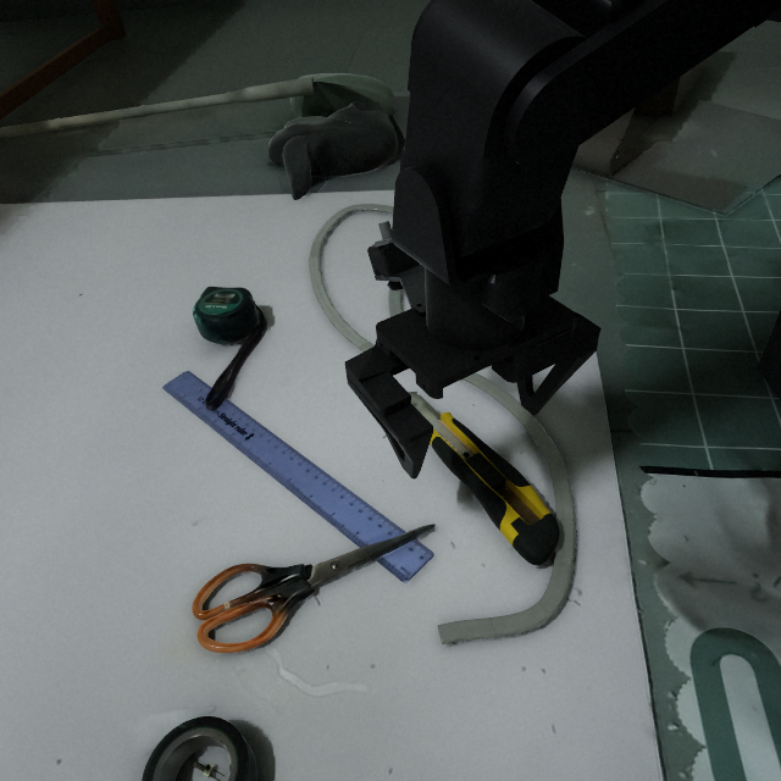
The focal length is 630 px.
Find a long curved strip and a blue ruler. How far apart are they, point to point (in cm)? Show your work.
Long curved strip: at (489, 627), depth ≈ 39.3 cm
Blue ruler: at (338, 510), depth ≈ 47.3 cm
Gap in the image plane ≈ 11.7 cm
Depth gap = 47.3 - 39.3 = 8.0 cm
Distance = √(gap in the image plane² + depth gap²) = √(11.7² + 8.0²) = 14.2 cm
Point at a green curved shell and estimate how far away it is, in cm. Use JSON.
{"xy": [339, 89], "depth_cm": 95.6}
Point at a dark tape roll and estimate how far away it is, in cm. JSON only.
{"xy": [187, 742], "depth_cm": 35.2}
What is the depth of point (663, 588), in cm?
40.9
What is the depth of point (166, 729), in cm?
37.5
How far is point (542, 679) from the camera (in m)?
0.374
